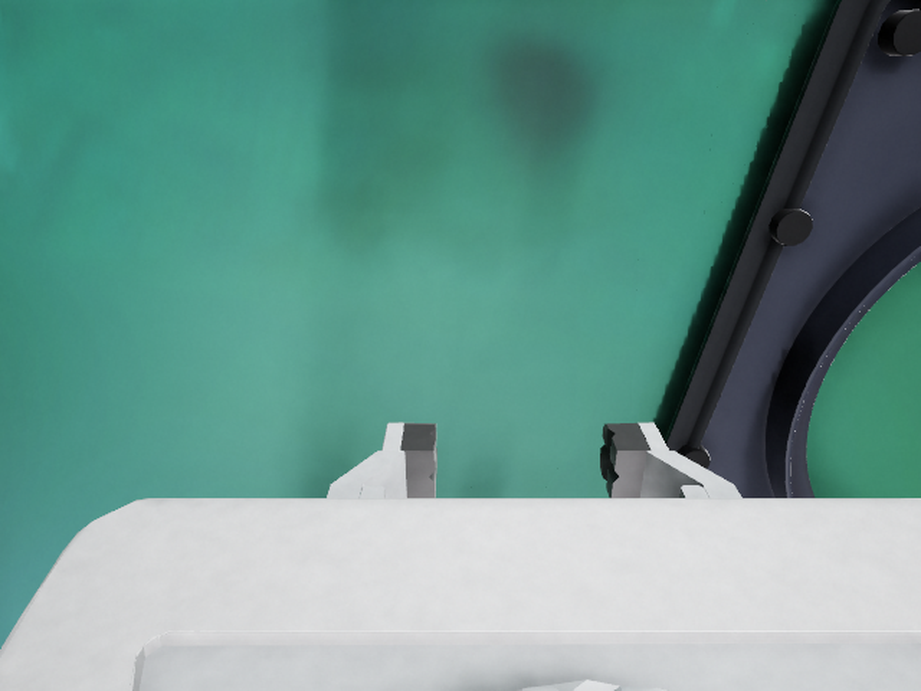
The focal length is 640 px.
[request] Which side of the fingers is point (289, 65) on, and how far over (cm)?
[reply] 7.6 cm left to line up with point (289, 65).
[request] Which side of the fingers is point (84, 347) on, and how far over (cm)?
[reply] 17.3 cm left to line up with point (84, 347).
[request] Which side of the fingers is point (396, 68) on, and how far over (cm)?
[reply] 4.0 cm left to line up with point (396, 68).
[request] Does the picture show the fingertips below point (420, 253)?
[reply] Yes.
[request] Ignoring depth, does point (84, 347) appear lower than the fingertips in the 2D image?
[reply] No.
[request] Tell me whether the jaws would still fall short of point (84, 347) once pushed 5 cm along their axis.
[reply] yes
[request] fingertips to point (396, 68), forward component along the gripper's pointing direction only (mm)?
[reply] Estimated 72 mm.
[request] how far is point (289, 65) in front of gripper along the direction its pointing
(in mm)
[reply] 71 mm forward.
